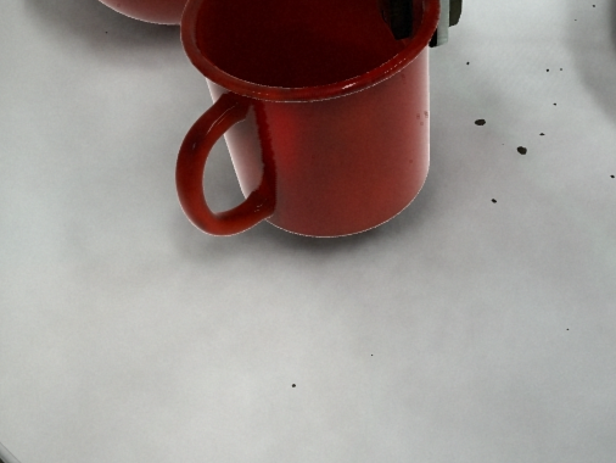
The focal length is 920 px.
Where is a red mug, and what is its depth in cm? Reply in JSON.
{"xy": [331, 73], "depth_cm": 39.7}
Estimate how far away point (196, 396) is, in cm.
33.1
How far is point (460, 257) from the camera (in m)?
0.364
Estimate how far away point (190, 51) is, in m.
0.312
